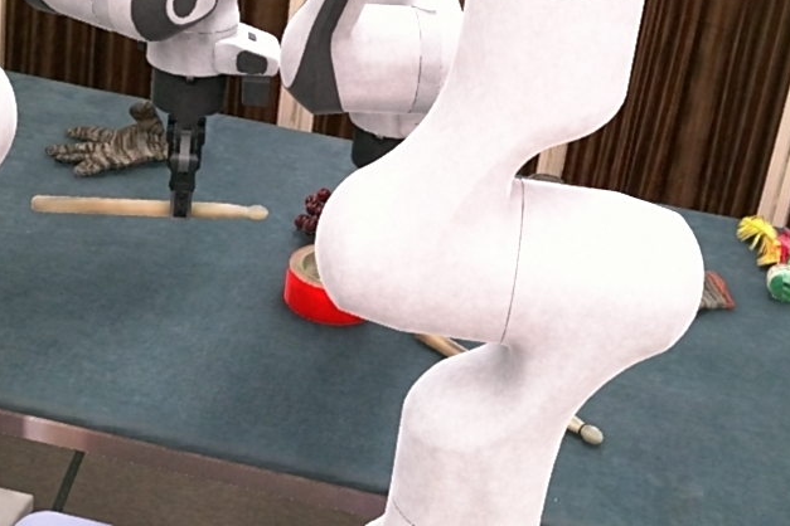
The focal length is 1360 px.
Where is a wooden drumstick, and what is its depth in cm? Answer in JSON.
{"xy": [42, 201], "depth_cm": 140.5}
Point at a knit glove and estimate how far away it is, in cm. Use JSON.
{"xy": [131, 149], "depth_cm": 172.0}
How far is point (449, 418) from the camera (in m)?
0.911
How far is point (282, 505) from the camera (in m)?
2.240
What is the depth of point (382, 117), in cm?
129.9
